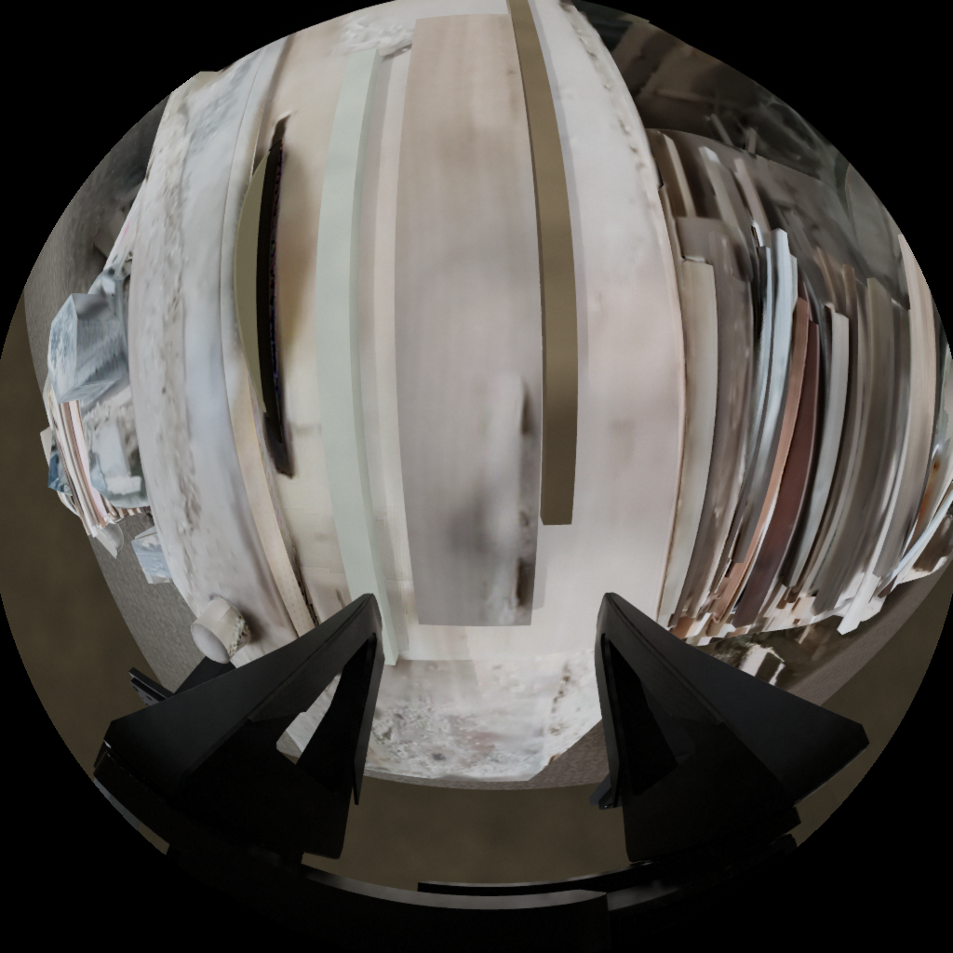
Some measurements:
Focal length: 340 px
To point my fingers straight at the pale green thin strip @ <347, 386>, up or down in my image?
Up.
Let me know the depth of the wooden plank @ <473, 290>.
10.2 cm.
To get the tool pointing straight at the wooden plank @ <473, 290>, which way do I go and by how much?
Left by 0.6 cm, up by 9.1 cm.
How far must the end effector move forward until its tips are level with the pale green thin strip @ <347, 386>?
4.5 cm.
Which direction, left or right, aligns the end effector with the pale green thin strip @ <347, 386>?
Left.
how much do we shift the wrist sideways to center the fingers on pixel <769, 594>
Right by 30.3 cm.
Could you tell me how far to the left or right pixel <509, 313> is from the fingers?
Right by 0.7 cm.
